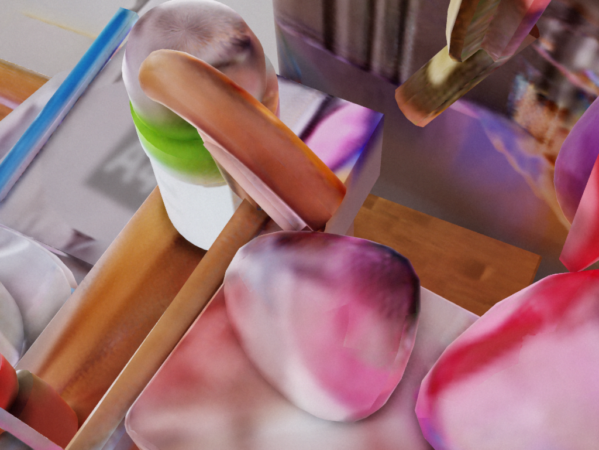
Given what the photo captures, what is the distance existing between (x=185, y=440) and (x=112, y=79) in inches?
17.12

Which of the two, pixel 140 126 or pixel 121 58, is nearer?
pixel 140 126

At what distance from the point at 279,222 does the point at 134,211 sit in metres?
0.289

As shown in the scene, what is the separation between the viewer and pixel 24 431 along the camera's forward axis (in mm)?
200

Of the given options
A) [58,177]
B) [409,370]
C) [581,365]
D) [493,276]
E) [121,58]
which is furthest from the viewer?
[493,276]

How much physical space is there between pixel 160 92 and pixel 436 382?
160 millimetres

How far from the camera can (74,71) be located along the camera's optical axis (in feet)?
2.096

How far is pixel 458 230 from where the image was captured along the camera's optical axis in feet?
2.766

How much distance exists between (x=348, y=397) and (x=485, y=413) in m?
0.049

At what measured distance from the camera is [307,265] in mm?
278

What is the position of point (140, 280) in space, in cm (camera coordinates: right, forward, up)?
(-9.2, 42.8, -3.2)

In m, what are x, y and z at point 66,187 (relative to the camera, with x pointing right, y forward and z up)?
(-0.184, 0.588, 0.029)

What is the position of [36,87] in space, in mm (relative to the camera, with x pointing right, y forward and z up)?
(-355, 1002, 185)

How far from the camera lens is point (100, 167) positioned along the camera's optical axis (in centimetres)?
59.8

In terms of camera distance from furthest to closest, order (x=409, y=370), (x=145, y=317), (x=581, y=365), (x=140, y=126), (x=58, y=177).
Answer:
(x=58, y=177) > (x=145, y=317) > (x=140, y=126) > (x=409, y=370) > (x=581, y=365)

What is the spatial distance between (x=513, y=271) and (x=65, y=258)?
0.480 metres

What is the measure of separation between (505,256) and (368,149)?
0.905 ft

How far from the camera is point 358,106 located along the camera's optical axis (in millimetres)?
636

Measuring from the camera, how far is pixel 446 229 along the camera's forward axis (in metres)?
0.845

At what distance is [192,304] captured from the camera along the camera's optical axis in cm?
31.7

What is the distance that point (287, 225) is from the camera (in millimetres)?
314

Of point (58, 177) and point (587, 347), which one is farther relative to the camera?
point (58, 177)

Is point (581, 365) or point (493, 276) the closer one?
point (581, 365)
